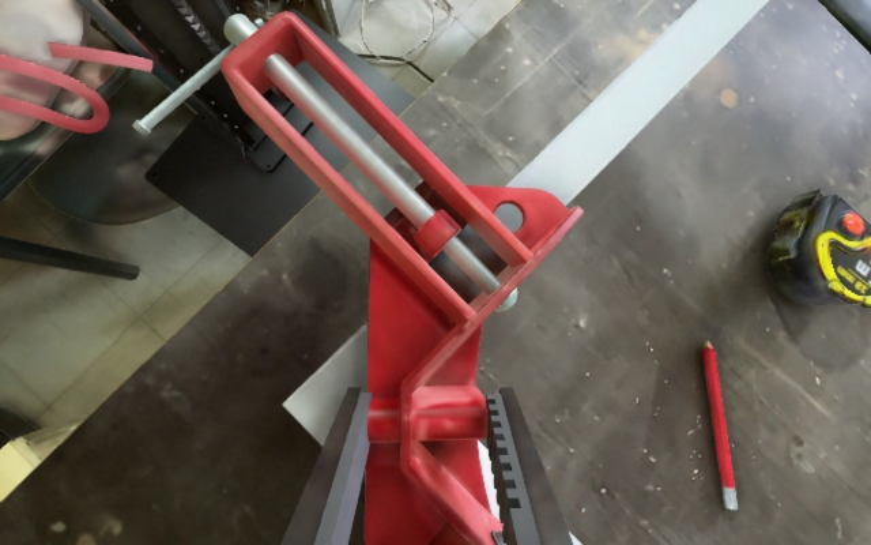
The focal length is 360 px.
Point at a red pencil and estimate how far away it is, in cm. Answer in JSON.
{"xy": [716, 399], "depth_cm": 23.9}
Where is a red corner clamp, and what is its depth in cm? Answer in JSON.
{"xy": [434, 497], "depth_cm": 8.8}
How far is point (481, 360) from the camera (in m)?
0.236
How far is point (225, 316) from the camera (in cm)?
22.6
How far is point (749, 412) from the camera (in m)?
0.247
